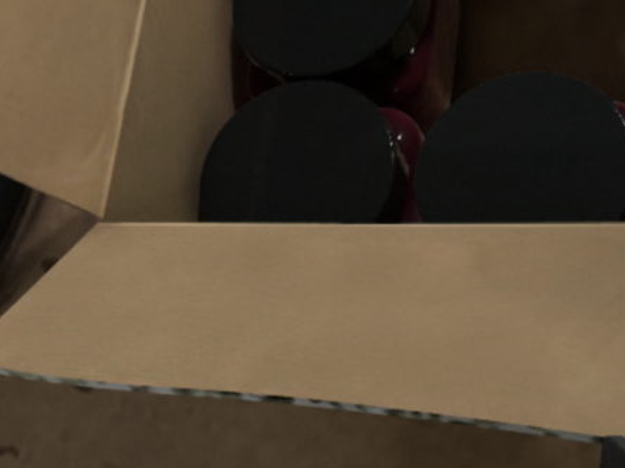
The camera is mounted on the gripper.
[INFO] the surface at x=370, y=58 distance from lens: 52.1 cm.
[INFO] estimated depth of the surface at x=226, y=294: 39.5 cm.
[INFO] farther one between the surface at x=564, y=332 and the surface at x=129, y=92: The surface at x=129, y=92.
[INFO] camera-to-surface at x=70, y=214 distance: 63.2 cm.
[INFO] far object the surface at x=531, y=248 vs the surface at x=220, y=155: The surface at x=220, y=155.
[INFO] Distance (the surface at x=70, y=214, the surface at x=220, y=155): 13.8 cm.
